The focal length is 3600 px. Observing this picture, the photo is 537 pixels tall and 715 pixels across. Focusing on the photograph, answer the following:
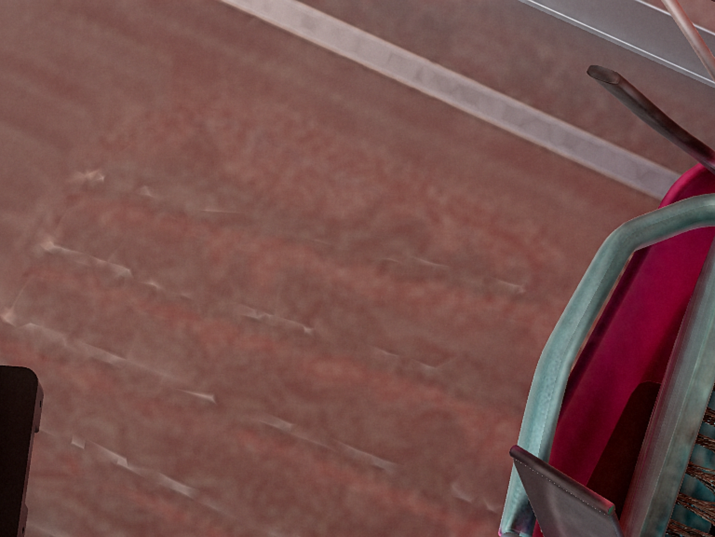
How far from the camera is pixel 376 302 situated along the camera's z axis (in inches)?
54.30

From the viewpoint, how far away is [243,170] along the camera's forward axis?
1401 millimetres

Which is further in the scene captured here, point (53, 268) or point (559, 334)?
point (53, 268)

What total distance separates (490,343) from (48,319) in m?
0.170

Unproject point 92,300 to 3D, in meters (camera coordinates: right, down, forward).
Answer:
(-0.102, 0.012, 1.387)

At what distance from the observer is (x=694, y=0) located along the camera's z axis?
4.422ft

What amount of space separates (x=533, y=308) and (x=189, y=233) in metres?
0.137

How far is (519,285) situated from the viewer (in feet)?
4.520

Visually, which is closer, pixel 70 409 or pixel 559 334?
pixel 559 334

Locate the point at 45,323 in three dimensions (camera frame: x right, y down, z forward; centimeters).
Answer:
(-12.0, 2.1, 138.6)

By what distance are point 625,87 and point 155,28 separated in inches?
11.16

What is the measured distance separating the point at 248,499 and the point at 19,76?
0.197 m

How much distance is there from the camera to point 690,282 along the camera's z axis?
1357 millimetres

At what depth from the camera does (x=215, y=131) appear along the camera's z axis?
1.406 meters

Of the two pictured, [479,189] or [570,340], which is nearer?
[570,340]

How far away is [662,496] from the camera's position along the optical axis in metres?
1.212

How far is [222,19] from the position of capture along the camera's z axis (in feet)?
4.671
